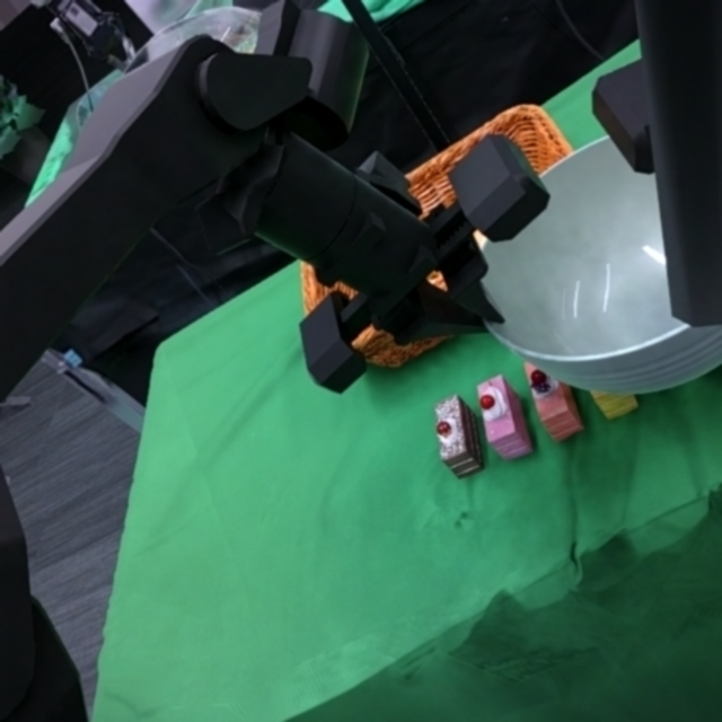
The camera sees the pink striped cake seen at <496, 394> at a depth of 62.4 centimetres.
Of the spot at <272, 280> and the brown striped cake seen at <463, 431>, the more distant from the viewpoint is the spot at <272, 280>.
Measured from the camera, the spot at <403, 102> is 120.4 centimetres away.
The estimated depth of the spot at <341, 195> from the camera is 40.4 centimetres.
The range from the camera to the spot at <311, 128> is 41.7 centimetres.
Relative to the camera, the spot at <491, 696> sits at a depth of 58.7 centimetres.
